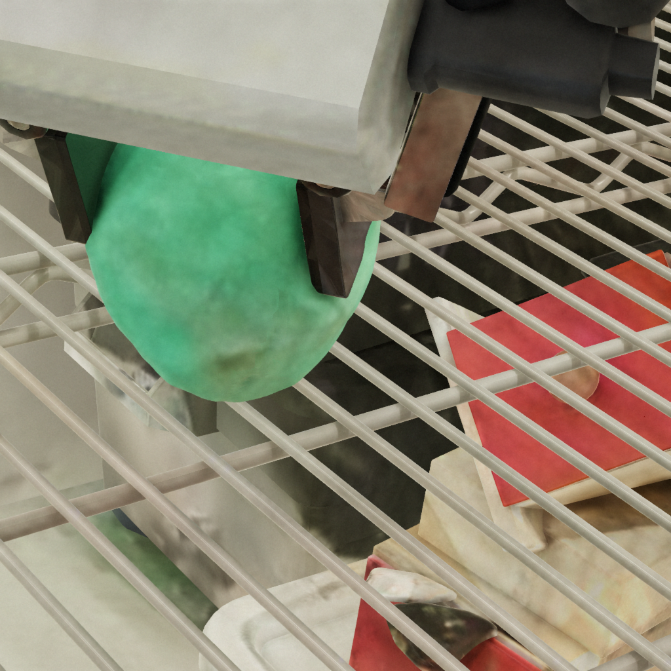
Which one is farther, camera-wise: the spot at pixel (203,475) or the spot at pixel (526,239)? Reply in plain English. That's the spot at pixel (526,239).
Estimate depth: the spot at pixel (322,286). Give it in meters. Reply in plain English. Maybe 0.385 meters.
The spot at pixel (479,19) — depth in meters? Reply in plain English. I'd estimate 0.199 meters.
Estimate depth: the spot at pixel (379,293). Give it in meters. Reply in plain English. Approximately 1.283 meters.
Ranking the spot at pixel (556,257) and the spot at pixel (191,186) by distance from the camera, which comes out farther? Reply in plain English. The spot at pixel (556,257) is deeper.
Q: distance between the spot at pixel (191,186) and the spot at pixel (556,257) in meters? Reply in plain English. Approximately 1.025 meters.
